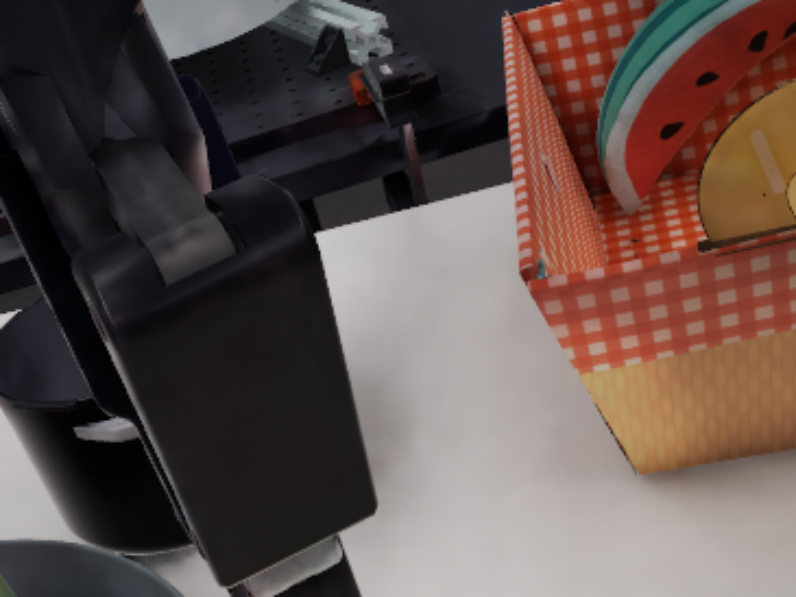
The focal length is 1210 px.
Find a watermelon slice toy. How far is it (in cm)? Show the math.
Location: (646, 105)
Edges: (660, 2), (736, 84)
Span in pixels = √((736 - 660)² + (84 - 2)²) = 112 px
Real span ≈ 4.9 cm
Depth = focal length × real span / span in pixels = 1210 × 4.9 / 112 = 52.9 cm
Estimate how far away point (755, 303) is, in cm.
36.0
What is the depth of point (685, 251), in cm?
34.7
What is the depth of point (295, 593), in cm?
21.4
